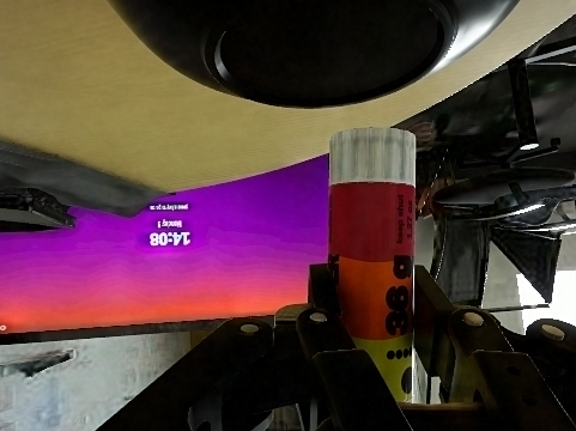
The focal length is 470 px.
Camera distance of point 204,196 in mm?

751 mm

Camera distance of point 402,29 in mm?

169 mm

Camera distance of point 377,93 in mm?

216 mm

Camera distance of the dark grey cloth @ 131,199 in mm?

610 mm

Camera distance of point 20,326 in mm?

666 mm

